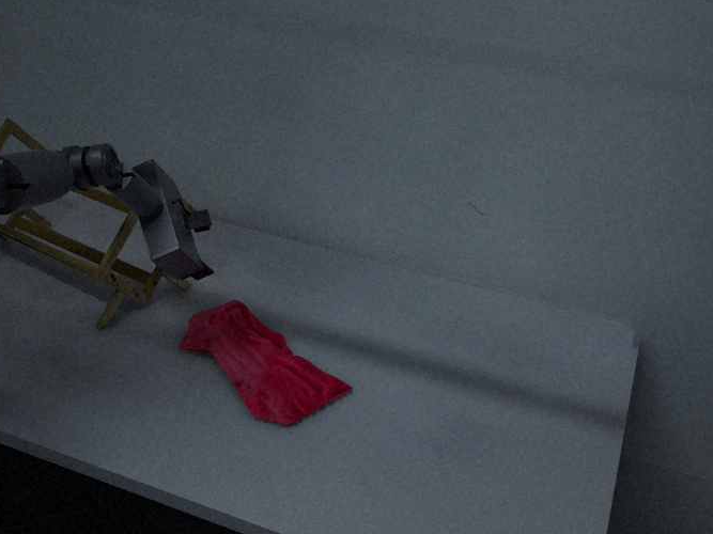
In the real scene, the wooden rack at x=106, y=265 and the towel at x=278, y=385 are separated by 1.2 feet, point to point.
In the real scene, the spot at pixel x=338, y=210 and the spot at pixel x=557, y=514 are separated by 2.8 feet, point to point.
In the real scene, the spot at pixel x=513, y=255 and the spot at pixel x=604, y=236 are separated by 0.6 feet, point to point.
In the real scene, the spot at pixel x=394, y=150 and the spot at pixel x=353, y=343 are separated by 1.4 feet, point to point.
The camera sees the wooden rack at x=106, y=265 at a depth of 4.4 feet.
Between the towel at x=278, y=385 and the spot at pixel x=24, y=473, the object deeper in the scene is the spot at pixel x=24, y=473.
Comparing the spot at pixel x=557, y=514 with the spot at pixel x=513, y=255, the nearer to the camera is the spot at pixel x=557, y=514.
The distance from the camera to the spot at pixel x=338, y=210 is 5.6 feet.
